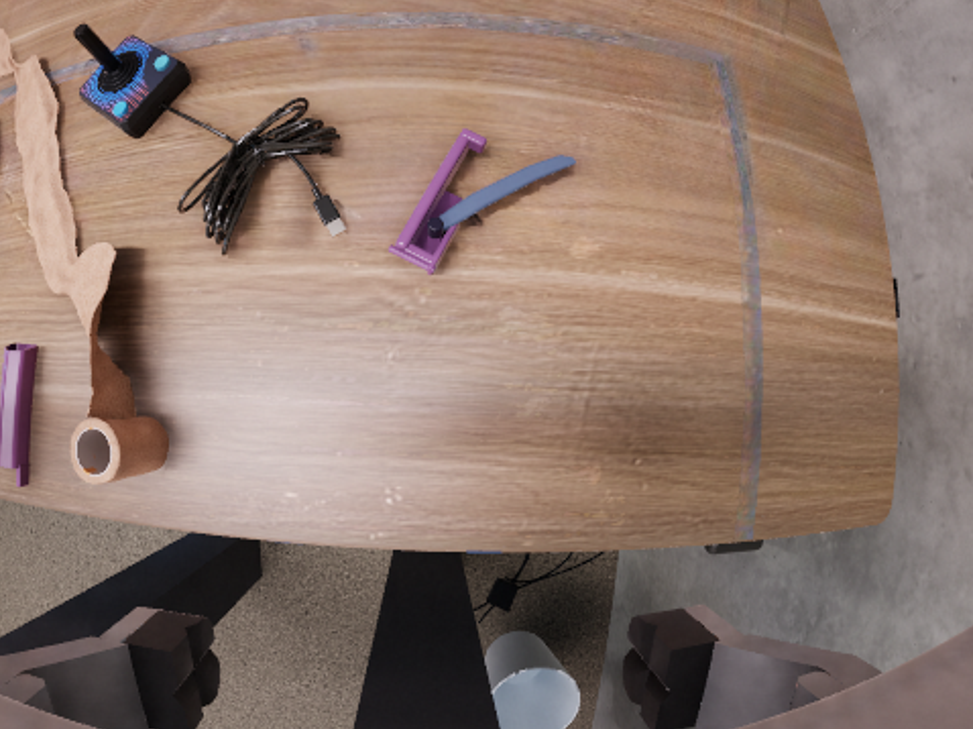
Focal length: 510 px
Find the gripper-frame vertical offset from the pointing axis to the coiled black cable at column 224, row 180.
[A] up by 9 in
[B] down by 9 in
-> A
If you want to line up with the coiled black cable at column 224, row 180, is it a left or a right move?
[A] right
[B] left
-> B
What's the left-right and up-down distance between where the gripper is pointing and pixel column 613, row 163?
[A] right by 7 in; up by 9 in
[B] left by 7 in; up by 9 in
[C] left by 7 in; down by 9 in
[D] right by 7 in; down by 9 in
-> A
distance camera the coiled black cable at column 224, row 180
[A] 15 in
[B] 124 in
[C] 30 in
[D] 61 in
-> A
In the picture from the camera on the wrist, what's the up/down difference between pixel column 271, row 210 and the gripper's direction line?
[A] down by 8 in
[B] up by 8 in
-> B
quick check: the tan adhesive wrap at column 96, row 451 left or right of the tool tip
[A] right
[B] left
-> B
